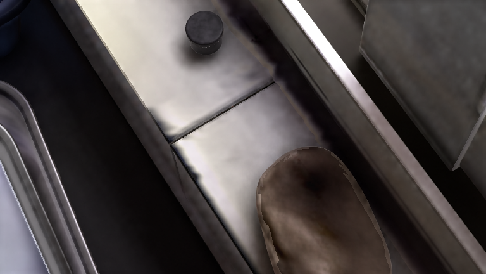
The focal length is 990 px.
The range from the camera to the small black cylinder at (207, 40) is 34 centimeters.
